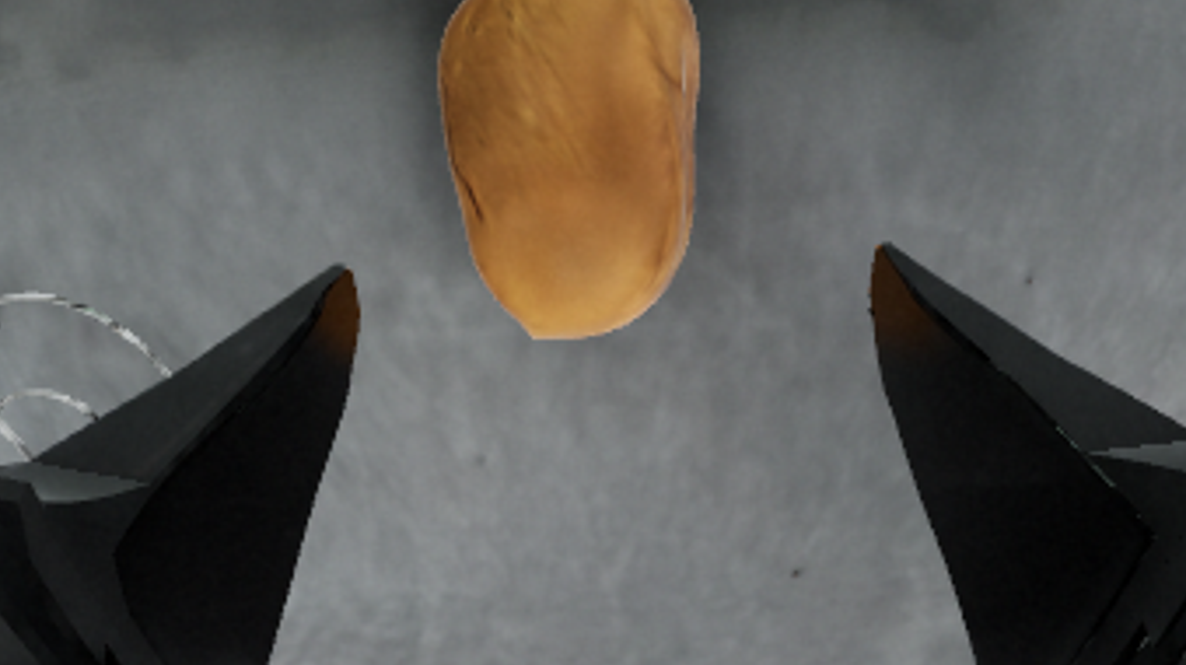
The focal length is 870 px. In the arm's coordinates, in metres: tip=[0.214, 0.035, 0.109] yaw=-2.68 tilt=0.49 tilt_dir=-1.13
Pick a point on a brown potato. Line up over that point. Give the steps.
Brown potato: pixel (551, 183)
Spot straight below the gripper: (614, 263)
Offset right in the image ≈ -0.012 m
Offset up in the image ≈ 0.016 m
Image right, in the arm's axes = (cos(yaw), sin(yaw)) = (cos(-2.68), sin(-2.68)) = (-0.895, -0.445)
Image up, in the arm's axes = (-sin(yaw), cos(yaw)) = (0.445, -0.895)
Move = offset right · image right + offset up · image up = -0.012 · (-0.895, -0.445) + 0.016 · (0.445, -0.895) = (0.018, -0.009) m
New position = tip + move = (0.214, 0.035) + (0.018, -0.009) = (0.232, 0.026) m
Distance to move = √(0.018² + (-0.009)²) = 0.02012 m
Lined up to begin with (within 0.02 m)? 0.02012 ≥ 0.02, so no
